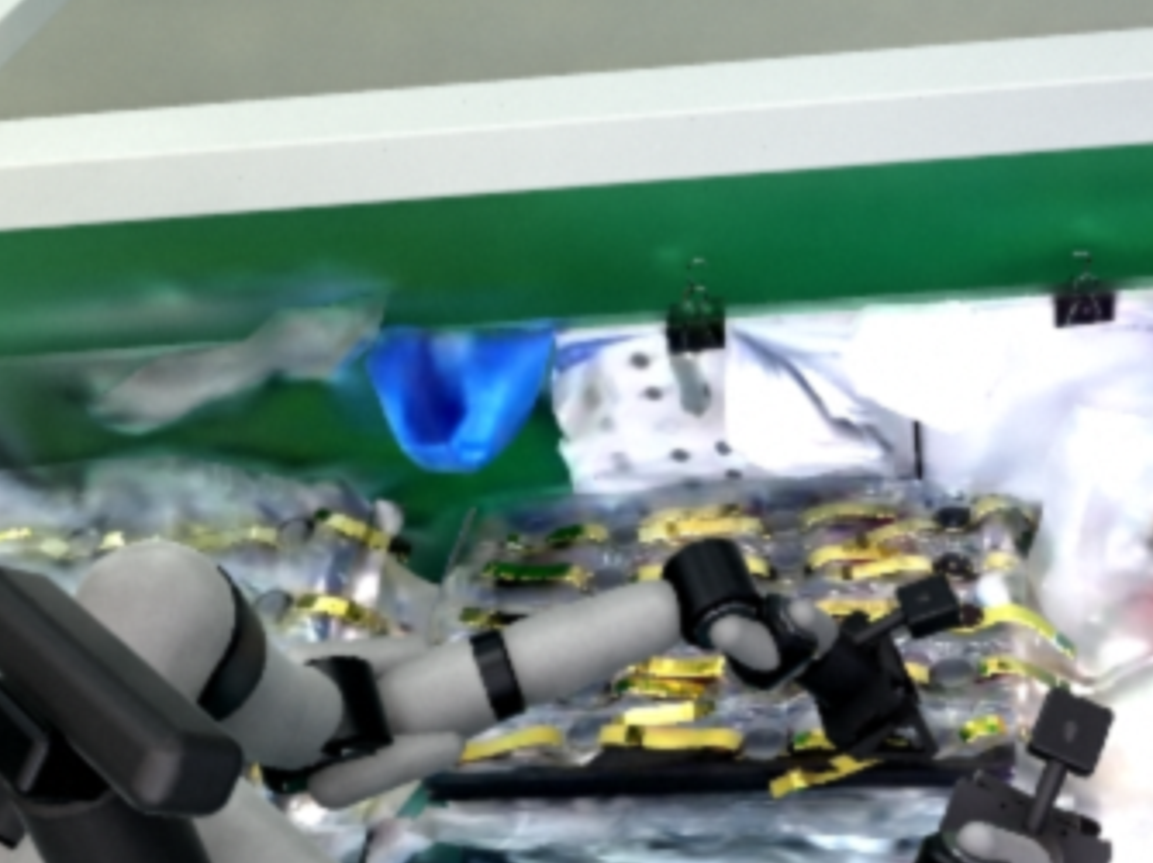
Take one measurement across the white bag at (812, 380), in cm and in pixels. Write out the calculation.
Real size ≈ 14.1 cm
Endpoints: (809, 475), (814, 325)
Apparent size = √((814 - 809)² + (475 - 325)²) = 150 px
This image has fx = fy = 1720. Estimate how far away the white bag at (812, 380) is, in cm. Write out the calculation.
Depth = focal length · real size / apparent size = 1720 · 14.1 / 150 = 161.7 cm
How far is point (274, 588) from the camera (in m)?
1.606
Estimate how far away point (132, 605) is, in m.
0.884
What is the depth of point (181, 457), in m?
1.733
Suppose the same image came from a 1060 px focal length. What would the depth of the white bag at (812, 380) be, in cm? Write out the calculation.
Depth = focal length · real size / apparent size = 1060 · 14.1 / 150 = 99.6 cm
